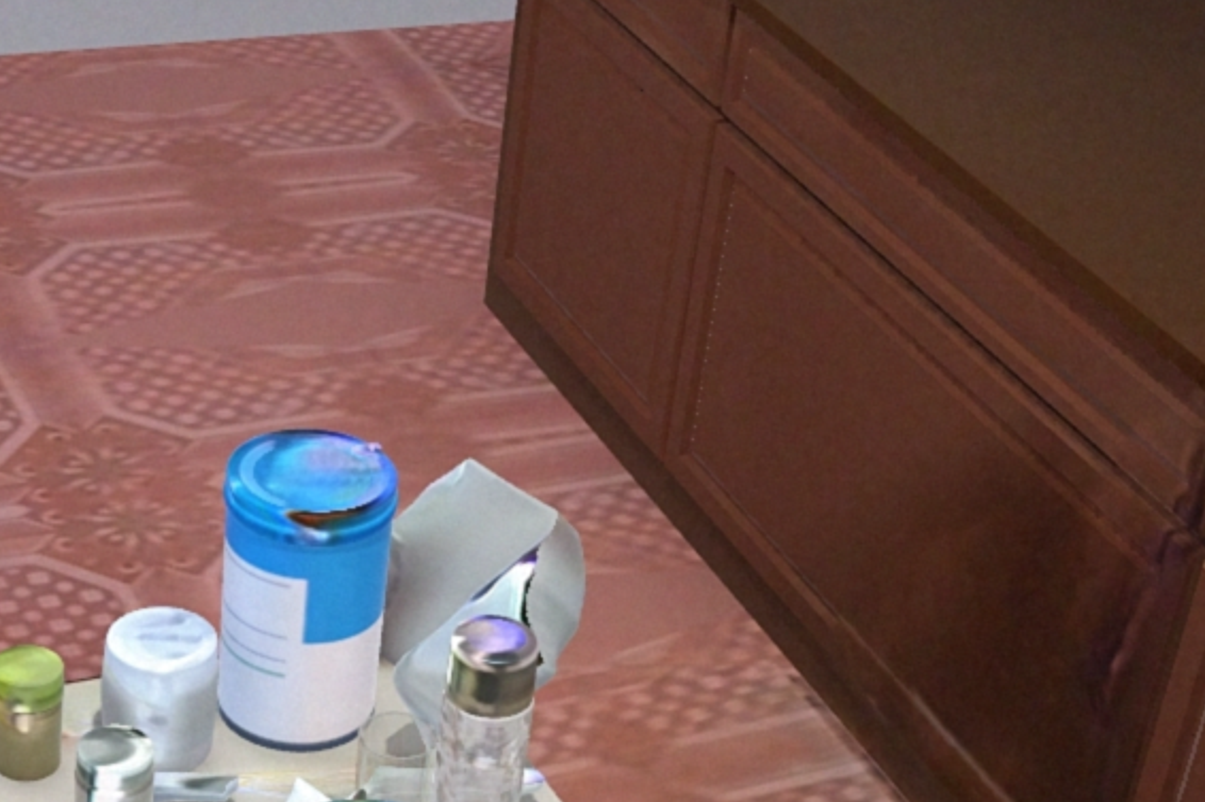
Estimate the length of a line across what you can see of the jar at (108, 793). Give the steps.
Real size ≈ 5.7 cm
Edge pixels: (74, 793), (153, 793)
Size in pixels = 153 - 74 = 79 px
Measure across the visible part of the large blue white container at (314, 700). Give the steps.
Real size ≈ 12.5 cm
Edge pixels: (221, 627), (380, 640)
Size in pixels = √((380 - 221)² + (640 - 627)²) = 160 px
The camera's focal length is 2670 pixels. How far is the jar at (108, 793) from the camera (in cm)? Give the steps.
Depth = focal length · real size / size in pixels = 2670 · 5.7 / 79 = 192.6 cm
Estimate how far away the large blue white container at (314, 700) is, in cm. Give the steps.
Depth = focal length · real size / size in pixels = 2670 · 12.5 / 160 = 208.6 cm
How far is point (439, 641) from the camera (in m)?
2.06
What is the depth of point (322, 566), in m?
2.02
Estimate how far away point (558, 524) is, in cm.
209.6
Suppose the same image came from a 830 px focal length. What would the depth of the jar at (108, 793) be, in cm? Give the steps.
Depth = focal length · real size / size in pixels = 830 · 5.7 / 79 = 59.9 cm
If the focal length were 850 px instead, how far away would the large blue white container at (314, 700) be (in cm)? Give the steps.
Depth = focal length · real size / size in pixels = 850 · 12.5 / 160 = 66.4 cm
